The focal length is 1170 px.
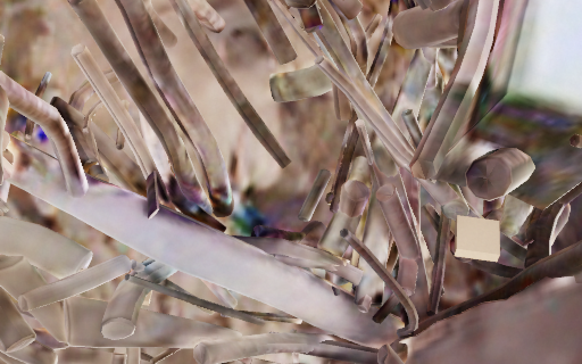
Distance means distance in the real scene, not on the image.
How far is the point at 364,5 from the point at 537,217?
9.3 centimetres

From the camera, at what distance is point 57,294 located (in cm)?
28.1

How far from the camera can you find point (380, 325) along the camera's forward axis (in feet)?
1.13

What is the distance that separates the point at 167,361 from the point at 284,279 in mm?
64

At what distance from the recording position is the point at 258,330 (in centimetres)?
36.6

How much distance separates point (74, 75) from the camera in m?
0.37

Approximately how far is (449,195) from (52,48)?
0.14m

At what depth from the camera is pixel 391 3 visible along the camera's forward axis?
37.6 cm

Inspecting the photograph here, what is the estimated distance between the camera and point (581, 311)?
0.863 feet

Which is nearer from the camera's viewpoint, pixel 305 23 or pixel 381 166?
pixel 305 23

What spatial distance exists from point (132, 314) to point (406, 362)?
0.07m

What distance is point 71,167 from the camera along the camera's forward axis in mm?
268

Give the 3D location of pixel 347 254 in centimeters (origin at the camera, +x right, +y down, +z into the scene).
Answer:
(1.7, 2.2, 35.9)

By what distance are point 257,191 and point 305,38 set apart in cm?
10.0

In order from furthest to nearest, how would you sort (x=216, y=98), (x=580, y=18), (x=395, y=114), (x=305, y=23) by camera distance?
(x=216, y=98) > (x=395, y=114) > (x=305, y=23) > (x=580, y=18)

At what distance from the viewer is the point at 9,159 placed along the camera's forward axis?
27.8 cm

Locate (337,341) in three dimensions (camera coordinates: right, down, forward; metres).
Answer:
(0.013, 0.047, 0.340)

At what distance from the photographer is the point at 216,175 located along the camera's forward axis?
0.34 m

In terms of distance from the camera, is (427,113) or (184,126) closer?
(184,126)

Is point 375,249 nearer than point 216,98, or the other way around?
point 375,249

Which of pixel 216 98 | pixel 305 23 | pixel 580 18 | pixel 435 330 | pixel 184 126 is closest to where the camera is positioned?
pixel 580 18

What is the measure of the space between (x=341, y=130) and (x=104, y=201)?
0.12 meters

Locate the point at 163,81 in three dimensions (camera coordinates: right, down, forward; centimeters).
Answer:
(-3.4, -2.7, 31.0)
